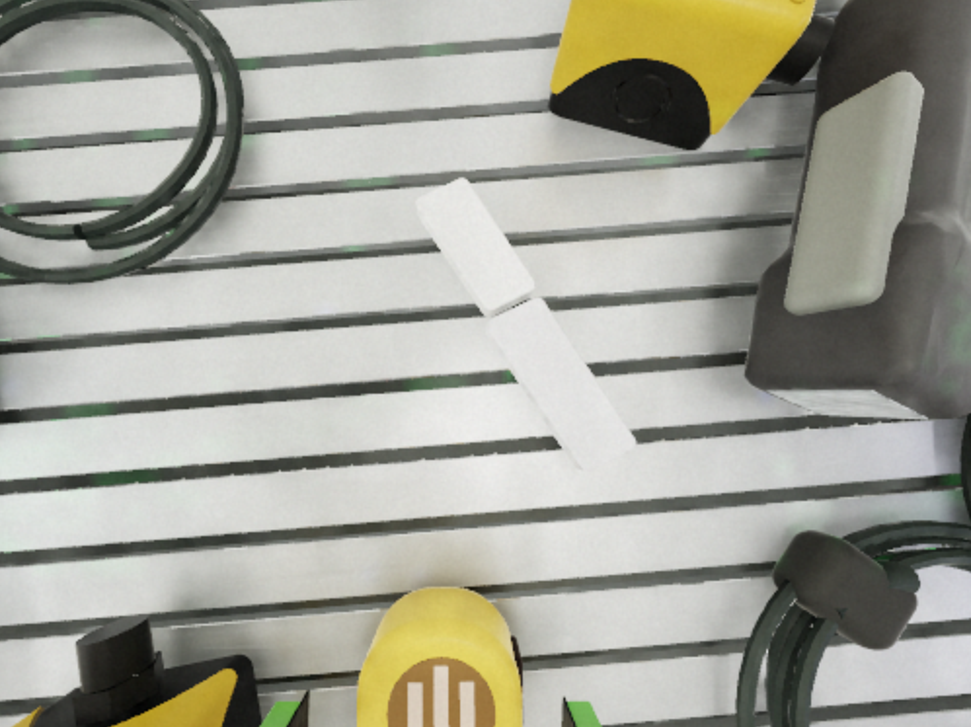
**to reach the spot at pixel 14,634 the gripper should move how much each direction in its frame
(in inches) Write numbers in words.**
Left seven inches, then up zero inches, then forward one inch

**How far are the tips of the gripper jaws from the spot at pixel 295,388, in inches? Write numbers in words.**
Five inches

